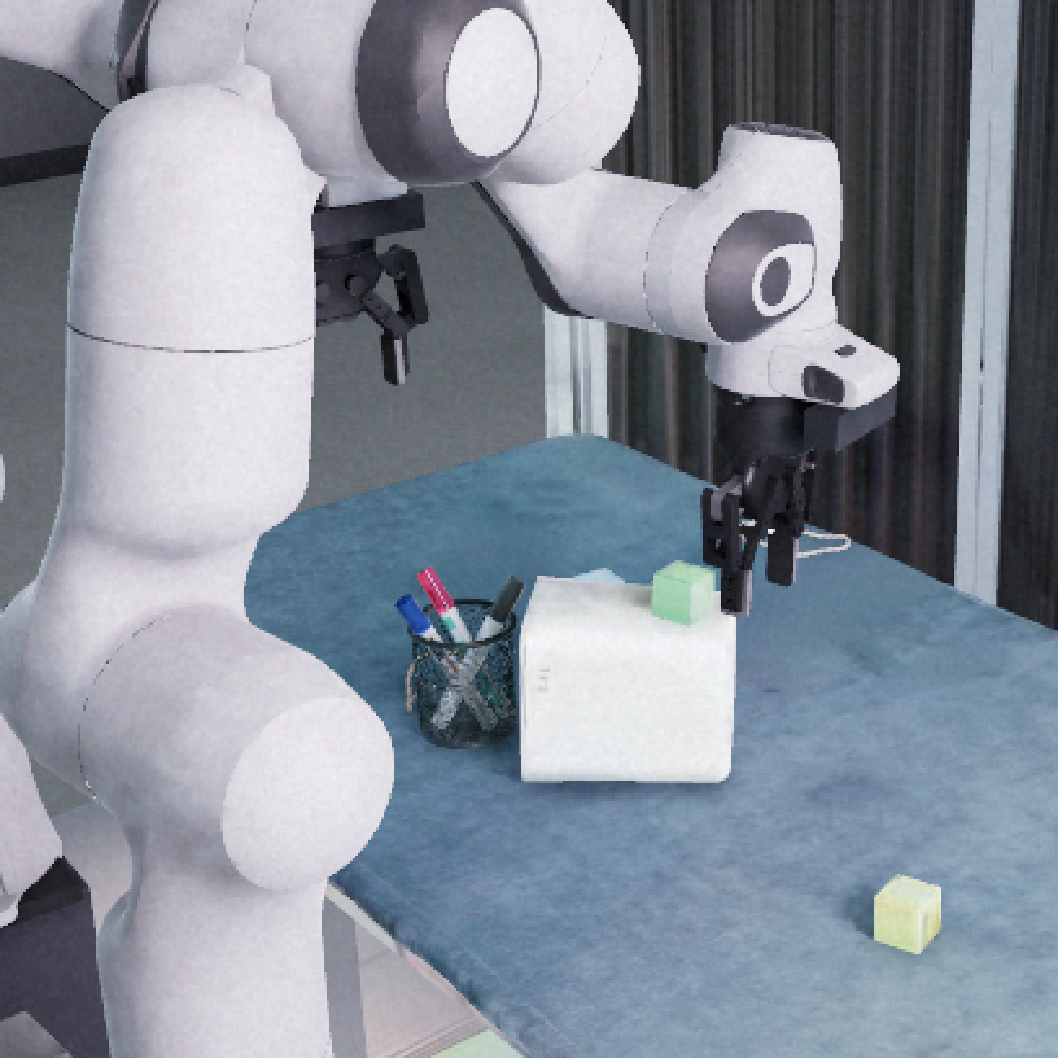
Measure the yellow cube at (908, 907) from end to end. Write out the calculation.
Real size ≈ 4.5 cm
Endpoints: (896, 945), (918, 881)
Apparent size = √((918 − 896)² + (945 − 881)²) = 68 px
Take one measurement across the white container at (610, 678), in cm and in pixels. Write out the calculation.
Real size ≈ 16.1 cm
Endpoints: (521, 678), (733, 678)
Apparent size = 733 − 521 = 212 px
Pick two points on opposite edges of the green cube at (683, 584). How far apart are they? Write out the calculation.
Real size ≈ 4.9 cm
Endpoints: (680, 624), (686, 562)
Apparent size = √((686 − 680)² + (624 − 562)²) = 62 px
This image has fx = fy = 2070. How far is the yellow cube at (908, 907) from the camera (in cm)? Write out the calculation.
Distance = focal length × real size / apparent size = 2070 × 4.5 / 68 = 137.0 cm
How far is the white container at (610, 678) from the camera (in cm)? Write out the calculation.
Distance = focal length × real size / apparent size = 2070 × 16.1 / 212 = 157.2 cm
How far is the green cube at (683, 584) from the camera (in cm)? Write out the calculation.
Distance = focal length × real size / apparent size = 2070 × 4.9 / 62 = 163.6 cm
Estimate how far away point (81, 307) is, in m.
0.92
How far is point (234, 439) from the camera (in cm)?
92.6
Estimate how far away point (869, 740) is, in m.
1.68
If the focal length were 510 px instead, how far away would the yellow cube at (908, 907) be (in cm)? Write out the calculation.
Distance = focal length × real size / apparent size = 510 × 4.5 / 68 = 33.8 cm
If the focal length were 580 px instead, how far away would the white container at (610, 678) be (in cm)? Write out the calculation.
Distance = focal length × real size / apparent size = 580 × 16.1 / 212 = 44.0 cm
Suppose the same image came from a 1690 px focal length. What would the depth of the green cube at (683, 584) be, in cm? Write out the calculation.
Distance = focal length × real size / apparent size = 1690 × 4.9 / 62 = 133.6 cm
